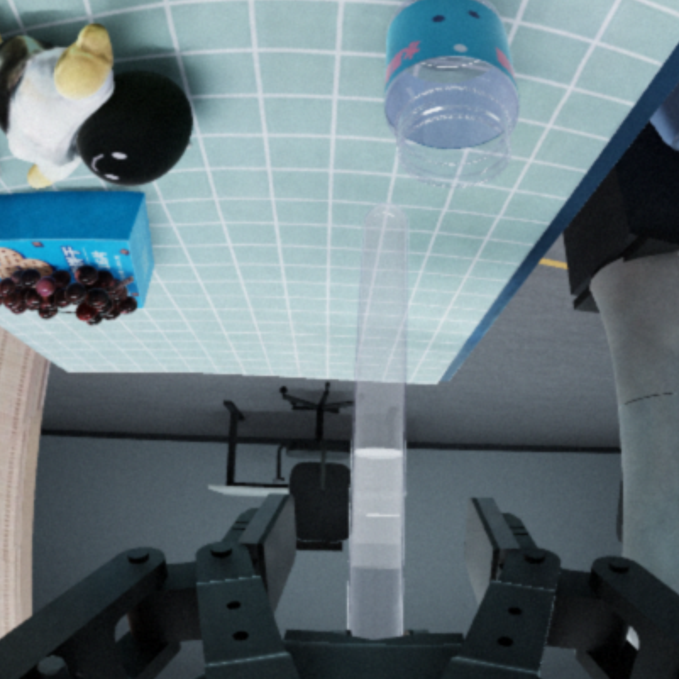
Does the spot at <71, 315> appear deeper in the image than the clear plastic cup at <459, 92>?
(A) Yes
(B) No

A

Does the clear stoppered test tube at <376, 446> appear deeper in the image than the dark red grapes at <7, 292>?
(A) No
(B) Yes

A

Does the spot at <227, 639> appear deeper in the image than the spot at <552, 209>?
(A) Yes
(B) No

B

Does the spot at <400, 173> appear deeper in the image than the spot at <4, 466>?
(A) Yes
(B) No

B

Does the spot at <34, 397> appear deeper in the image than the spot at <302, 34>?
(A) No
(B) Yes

B

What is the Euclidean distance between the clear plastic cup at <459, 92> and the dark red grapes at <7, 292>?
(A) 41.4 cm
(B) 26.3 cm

A

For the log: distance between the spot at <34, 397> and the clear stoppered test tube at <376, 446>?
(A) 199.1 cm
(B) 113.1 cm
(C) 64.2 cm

B

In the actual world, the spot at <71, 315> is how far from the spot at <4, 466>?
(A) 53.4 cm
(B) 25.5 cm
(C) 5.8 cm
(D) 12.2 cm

A

